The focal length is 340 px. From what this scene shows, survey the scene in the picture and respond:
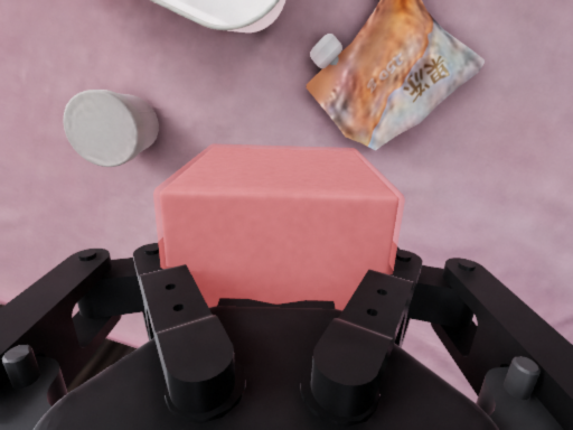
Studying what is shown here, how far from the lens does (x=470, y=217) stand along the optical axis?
316mm

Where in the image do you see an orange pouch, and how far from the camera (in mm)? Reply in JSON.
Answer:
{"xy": [397, 64], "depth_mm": 239}

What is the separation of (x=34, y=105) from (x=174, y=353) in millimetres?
331

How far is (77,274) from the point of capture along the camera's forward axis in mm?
95

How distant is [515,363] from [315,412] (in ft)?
0.147

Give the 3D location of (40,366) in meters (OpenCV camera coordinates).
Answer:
(-0.055, 0.034, 0.075)

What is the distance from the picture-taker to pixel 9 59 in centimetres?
28.1

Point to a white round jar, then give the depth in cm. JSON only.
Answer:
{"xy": [149, 139], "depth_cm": 27.8}

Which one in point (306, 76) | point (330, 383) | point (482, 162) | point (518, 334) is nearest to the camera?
point (330, 383)

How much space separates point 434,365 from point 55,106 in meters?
0.467

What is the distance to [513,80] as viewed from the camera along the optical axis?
27.0 centimetres

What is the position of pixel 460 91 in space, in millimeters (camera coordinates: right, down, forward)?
(143, -101, 275)

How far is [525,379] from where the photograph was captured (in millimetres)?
69

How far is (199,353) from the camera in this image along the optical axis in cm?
6.1

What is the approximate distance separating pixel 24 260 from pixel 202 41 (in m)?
0.294

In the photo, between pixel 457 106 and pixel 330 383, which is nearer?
pixel 330 383

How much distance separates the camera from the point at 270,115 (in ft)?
0.948

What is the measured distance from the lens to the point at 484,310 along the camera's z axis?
0.088 m
